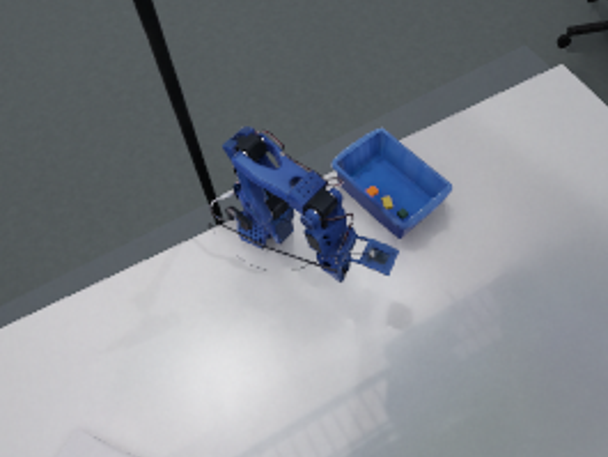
Input: Quick check: how far is point (60,281) from the blue bin seen at (402,166)? Reply in plain English.
Output: That's roughly 137.7 cm.
Input: Tell me the distance between the camera and the blue bin seen at (402,166). Reply in plain English.
Output: Approximately 91.9 cm.
Input: Could you estimate how far point (60,281) is from the camera? Reply in plain English.
Output: Its depth is about 170.5 cm.
Input: I want to know how far point (136,345) is from the camera. Reply in plain English.
Output: Approximately 78.0 cm.
Input: Judging by depth only, is point (49,258) nearer to the viewer than point (416,320)?
Output: No
Input: distance from camera to point (570,237)? Reply in plain English.
Output: That's 83.1 cm.
Input: Along the viewing direction, how far away is point (382,95)? Reply in plain English.
Output: Approximately 208.4 cm.
Input: What's the depth of point (322,405) in this frame? Reply in plain English.
Output: Around 70.2 cm.
